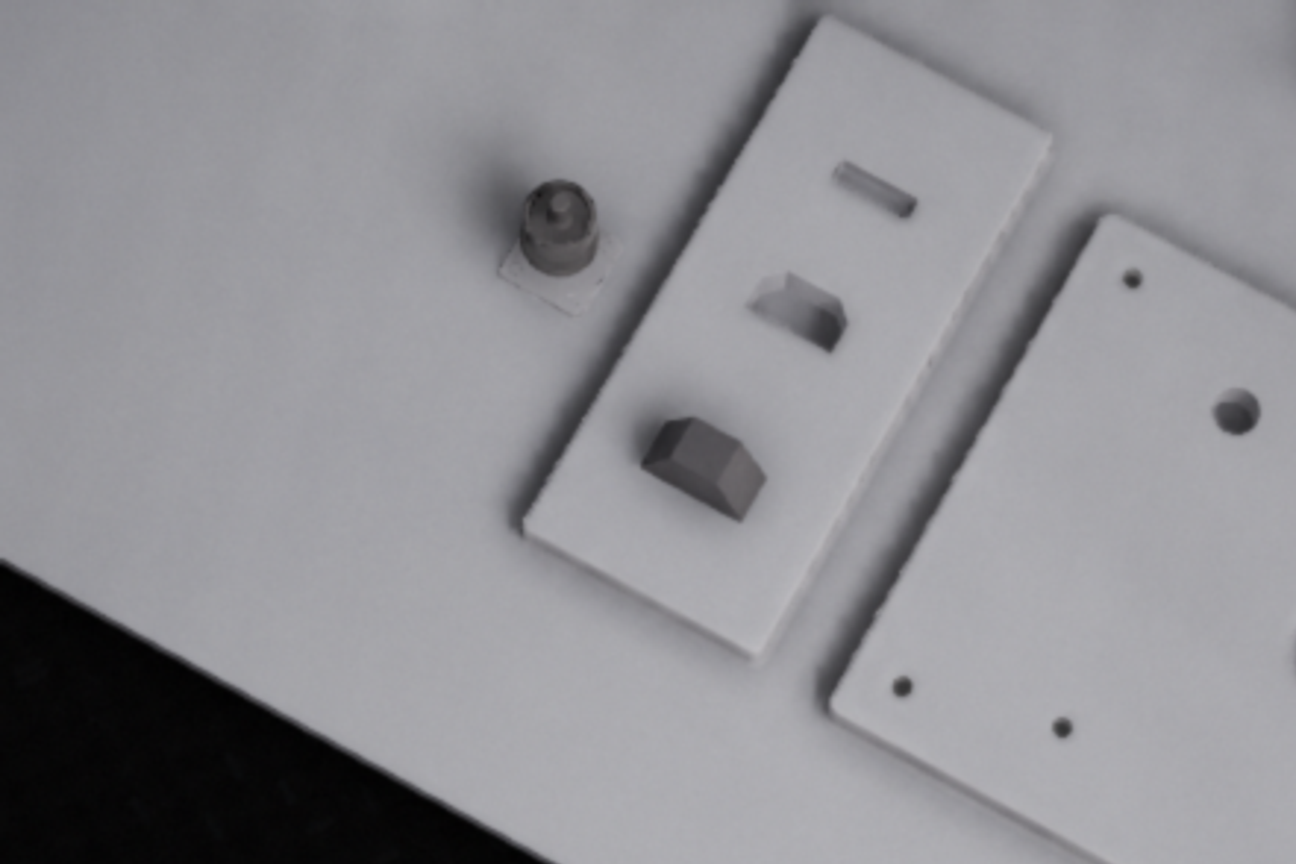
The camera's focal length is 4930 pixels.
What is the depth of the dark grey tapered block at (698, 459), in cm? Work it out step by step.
Physical size ~ 2.1 cm
Edges: (658, 437), (758, 492)
Size in pixels = sqrt((758 - 658)**2 + (492 - 437)**2) = 114 px
Depth = focal length * physical size / size in pixels = 4930 * 2.1 / 114 = 90.8 cm
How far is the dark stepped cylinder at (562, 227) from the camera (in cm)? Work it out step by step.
Physical size ~ 1.4 cm
Edges: (520, 227), (598, 227)
Size in pixels = 598 - 520 = 78 px
Depth = focal length * physical size / size in pixels = 4930 * 1.4 / 78 = 88.5 cm
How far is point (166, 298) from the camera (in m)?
0.921
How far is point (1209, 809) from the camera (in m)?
0.901
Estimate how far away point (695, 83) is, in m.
0.939
